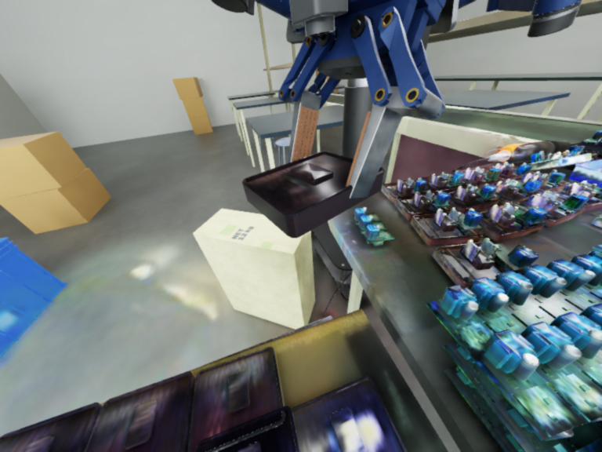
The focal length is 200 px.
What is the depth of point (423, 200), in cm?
43.1
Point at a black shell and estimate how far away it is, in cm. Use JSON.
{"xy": [321, 197], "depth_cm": 13.3}
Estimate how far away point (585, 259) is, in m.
0.194
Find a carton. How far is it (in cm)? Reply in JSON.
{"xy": [285, 289], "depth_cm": 79.4}
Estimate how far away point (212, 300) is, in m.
1.176
